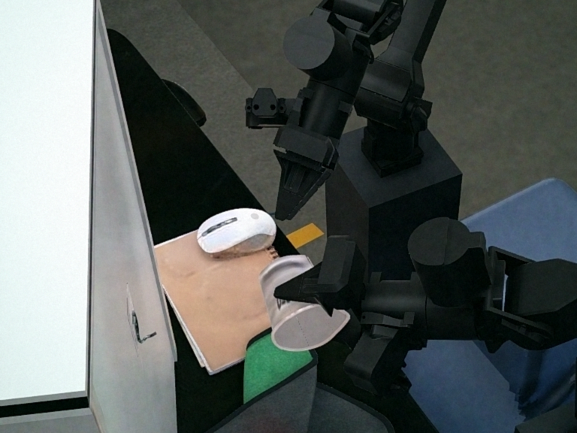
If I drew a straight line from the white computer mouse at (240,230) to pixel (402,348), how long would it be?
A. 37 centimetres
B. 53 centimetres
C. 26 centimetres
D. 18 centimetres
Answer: A. 37 centimetres
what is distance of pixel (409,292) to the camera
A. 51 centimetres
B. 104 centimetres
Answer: B. 104 centimetres
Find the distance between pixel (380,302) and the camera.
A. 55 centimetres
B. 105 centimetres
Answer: B. 105 centimetres
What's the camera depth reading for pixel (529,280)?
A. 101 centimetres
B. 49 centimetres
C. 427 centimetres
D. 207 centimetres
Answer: A. 101 centimetres
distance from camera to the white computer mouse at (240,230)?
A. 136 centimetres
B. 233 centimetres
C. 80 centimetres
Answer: A. 136 centimetres
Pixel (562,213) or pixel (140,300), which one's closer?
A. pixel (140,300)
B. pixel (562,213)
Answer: A. pixel (140,300)
